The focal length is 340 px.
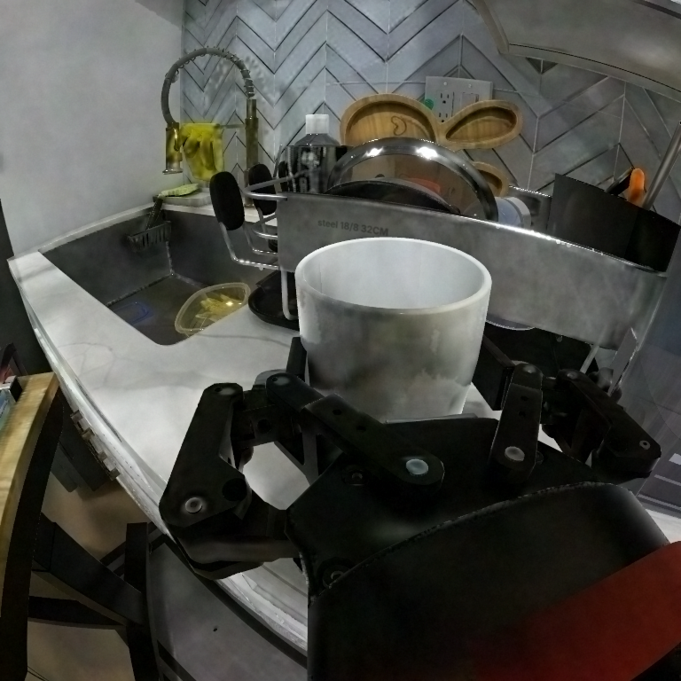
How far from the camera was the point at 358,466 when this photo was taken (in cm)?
8.3

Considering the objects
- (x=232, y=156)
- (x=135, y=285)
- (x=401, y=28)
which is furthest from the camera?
(x=135, y=285)

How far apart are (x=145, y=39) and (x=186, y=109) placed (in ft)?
0.937

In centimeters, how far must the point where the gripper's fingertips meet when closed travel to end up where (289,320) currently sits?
15.2

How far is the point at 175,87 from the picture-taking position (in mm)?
787

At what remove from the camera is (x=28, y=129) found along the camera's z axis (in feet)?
1.549

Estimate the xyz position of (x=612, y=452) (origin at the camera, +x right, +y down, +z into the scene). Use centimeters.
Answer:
(8.0, 3.3, 7.5)

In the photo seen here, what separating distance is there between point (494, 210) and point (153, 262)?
3.215 feet

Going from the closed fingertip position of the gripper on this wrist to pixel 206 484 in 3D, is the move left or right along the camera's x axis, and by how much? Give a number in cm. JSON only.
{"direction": "left", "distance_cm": 5.4}

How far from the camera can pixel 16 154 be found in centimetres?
47.3

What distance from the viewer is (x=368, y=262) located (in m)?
0.176

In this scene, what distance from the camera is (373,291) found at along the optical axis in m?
0.186

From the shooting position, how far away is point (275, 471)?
0.190 m

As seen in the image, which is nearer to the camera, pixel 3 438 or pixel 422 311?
pixel 422 311

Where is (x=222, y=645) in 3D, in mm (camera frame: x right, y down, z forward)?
(-339, 874, 662)

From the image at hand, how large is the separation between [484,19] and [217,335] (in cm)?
51.4

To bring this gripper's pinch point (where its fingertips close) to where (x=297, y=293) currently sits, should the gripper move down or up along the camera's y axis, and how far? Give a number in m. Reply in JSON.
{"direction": "up", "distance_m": 0.022}

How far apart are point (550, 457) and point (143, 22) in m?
1.246

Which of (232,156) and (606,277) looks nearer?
(606,277)

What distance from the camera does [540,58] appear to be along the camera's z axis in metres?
0.366

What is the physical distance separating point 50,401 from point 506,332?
0.742 meters

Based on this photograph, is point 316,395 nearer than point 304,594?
Yes

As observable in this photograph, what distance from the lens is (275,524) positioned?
7.0 cm

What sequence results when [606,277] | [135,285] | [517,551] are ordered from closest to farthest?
[517,551] < [606,277] < [135,285]

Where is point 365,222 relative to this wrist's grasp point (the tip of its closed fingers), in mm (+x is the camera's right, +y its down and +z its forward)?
(-6, -83, 49)

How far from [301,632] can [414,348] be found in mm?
551

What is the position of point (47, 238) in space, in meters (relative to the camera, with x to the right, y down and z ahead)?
(-0.780, -0.270, 0.648)
